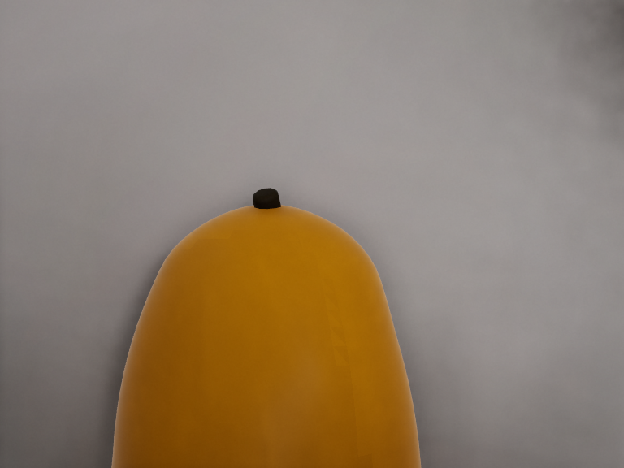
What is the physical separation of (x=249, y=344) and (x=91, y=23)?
9.9cm

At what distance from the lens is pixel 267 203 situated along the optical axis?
0.08m

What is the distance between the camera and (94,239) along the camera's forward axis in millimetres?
115

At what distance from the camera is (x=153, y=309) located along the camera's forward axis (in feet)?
0.25

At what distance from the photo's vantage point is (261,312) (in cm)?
6.8

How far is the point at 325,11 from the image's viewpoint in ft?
0.40

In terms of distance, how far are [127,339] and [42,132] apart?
5.5 centimetres

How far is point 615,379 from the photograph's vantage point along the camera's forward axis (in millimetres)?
111

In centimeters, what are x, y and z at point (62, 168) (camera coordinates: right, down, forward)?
(-6.1, -1.6, 11.7)

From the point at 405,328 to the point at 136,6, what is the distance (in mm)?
104

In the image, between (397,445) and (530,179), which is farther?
(530,179)

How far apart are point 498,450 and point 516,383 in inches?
0.61

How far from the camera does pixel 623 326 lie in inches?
4.43

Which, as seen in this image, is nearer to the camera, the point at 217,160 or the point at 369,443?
the point at 369,443

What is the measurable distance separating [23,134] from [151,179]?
0.111 ft

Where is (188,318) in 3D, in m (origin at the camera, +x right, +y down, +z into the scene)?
(-0.018, 0.012, 0.071)

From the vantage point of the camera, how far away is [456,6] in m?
0.12

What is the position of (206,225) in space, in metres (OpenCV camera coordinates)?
(-0.018, -0.001, 0.082)

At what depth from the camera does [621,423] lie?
0.361 ft

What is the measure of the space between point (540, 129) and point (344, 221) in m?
0.05

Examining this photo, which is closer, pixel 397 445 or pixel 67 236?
pixel 397 445
